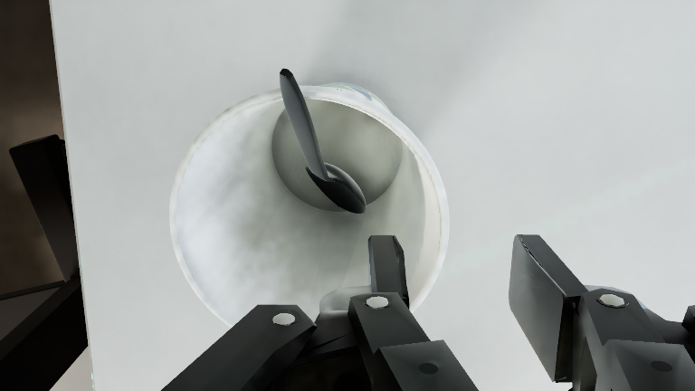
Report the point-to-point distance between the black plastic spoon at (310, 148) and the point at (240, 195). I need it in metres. 0.054 m.
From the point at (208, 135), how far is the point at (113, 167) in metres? 0.147 m.
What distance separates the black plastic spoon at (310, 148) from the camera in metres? 0.212 m.
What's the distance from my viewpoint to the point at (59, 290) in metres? 1.066 m.
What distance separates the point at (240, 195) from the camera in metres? 0.254 m.
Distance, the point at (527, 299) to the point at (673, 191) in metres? 0.180 m.
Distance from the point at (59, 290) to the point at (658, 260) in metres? 0.998 m.
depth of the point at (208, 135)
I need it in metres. 0.191 m.
